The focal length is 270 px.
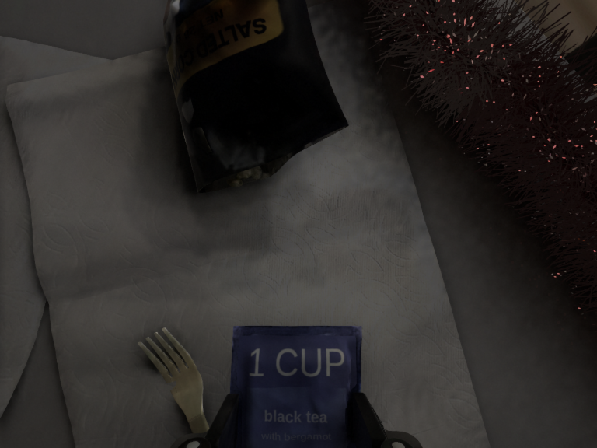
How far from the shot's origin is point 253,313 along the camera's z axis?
196 mm

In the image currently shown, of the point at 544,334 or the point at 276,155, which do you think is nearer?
the point at 276,155

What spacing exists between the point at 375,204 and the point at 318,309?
0.087 metres

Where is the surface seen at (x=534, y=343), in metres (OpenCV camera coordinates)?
(0.172, 0.087, 0.199)

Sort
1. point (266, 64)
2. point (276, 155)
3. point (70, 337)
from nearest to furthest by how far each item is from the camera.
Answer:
point (266, 64), point (276, 155), point (70, 337)

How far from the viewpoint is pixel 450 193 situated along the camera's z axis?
0.209m

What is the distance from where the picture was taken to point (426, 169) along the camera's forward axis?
8.31 inches

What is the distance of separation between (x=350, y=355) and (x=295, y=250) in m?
0.083

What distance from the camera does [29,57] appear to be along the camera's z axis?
0.712 ft

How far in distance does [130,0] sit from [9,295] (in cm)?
24.9

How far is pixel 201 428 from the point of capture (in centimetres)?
18.0

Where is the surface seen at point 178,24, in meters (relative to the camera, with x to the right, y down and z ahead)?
(-0.071, -0.118, 0.162)

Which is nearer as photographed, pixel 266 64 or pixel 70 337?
pixel 266 64

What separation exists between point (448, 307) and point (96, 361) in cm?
25.4

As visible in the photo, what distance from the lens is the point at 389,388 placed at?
0.192m

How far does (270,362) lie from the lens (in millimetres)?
136

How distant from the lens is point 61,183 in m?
0.206
